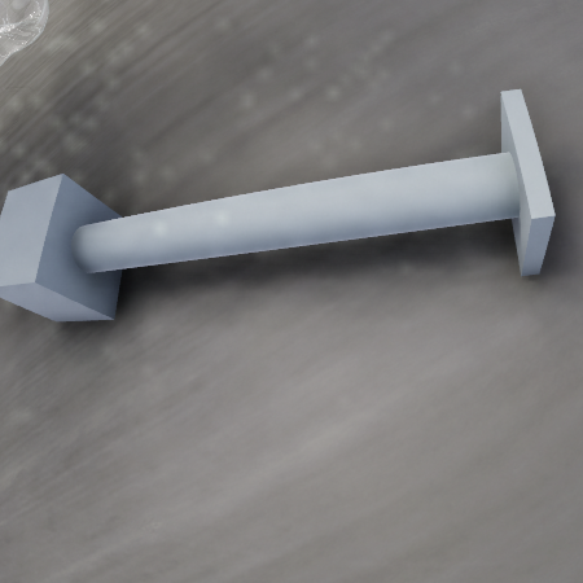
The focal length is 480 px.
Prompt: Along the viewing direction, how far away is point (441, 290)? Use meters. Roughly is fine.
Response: ~0.10 m.

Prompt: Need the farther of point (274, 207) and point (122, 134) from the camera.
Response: Point (122, 134).

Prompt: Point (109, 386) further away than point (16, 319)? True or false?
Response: False.

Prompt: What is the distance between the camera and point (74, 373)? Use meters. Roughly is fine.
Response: ~0.13 m.

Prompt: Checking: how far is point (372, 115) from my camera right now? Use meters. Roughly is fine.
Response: ~0.12 m.

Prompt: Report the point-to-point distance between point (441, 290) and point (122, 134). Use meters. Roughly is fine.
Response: ~0.12 m.

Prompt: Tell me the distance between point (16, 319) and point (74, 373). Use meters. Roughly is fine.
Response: ~0.04 m.

